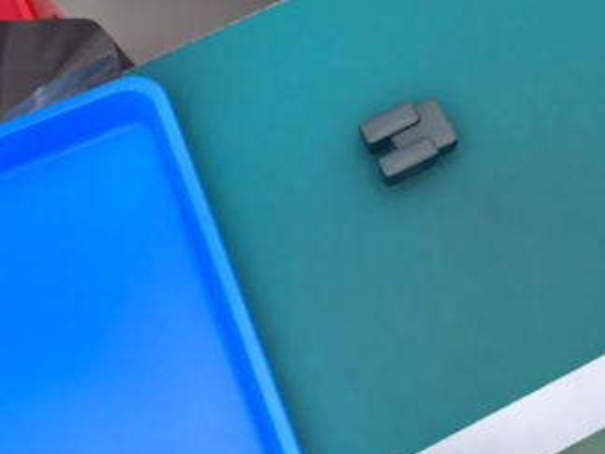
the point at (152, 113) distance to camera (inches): 22.1
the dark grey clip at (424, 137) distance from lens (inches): 20.7
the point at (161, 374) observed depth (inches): 20.7
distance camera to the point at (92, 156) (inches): 22.7
